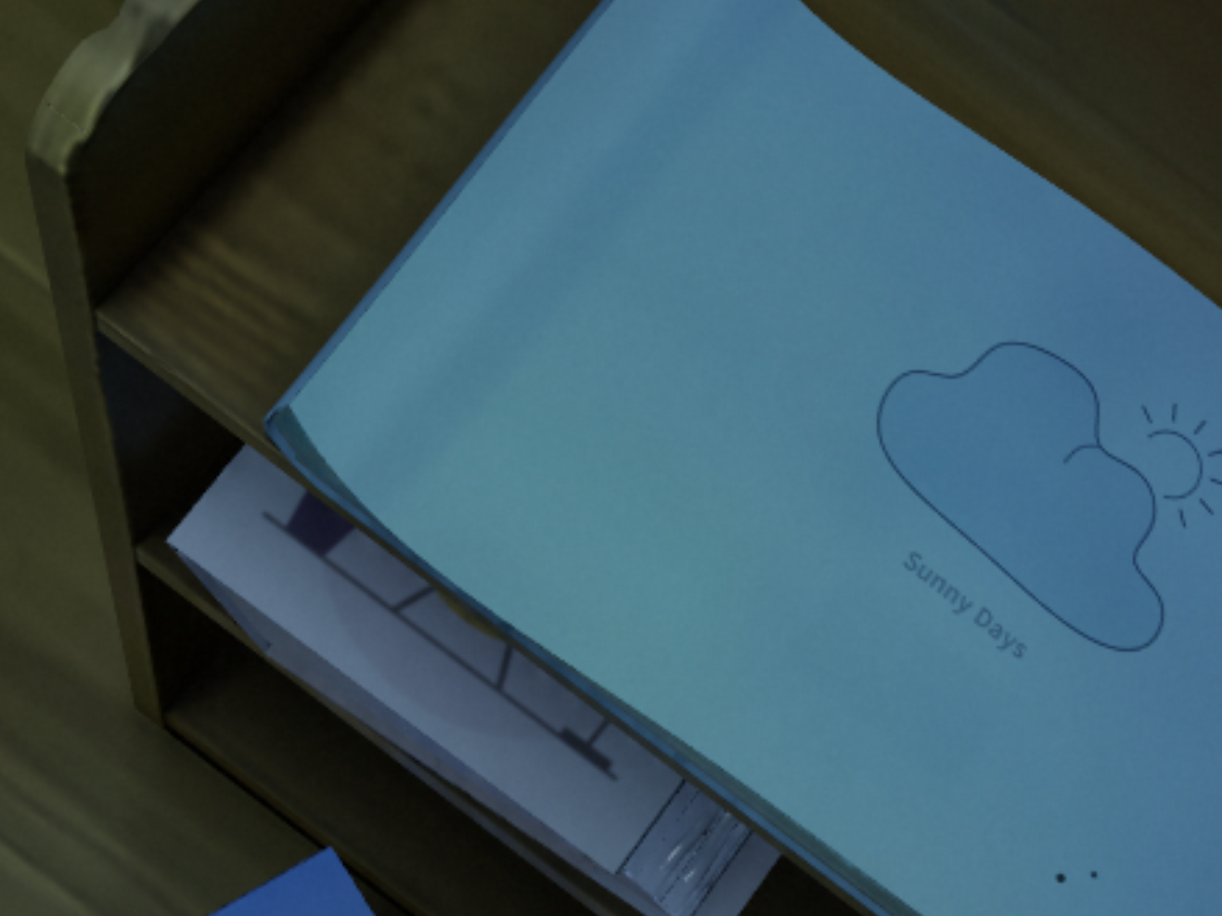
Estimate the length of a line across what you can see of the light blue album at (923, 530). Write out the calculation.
Real size ≈ 15.2 cm
Opposite edges: (715, 792), (1146, 252)
Apparent size = √((1146 − 715)² + (792 − 252)²) = 691 px
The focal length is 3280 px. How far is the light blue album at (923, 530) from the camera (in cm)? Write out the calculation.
Depth = focal length × real size ÷ apparent size = 3280 × 15.2 ÷ 691 = 72.2 cm
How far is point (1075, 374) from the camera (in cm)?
69.7
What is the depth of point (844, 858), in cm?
66.5
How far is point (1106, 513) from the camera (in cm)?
69.1
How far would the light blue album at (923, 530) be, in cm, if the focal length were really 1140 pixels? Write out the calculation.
Depth = focal length × real size ÷ apparent size = 1140 × 15.2 ÷ 691 = 25.1 cm
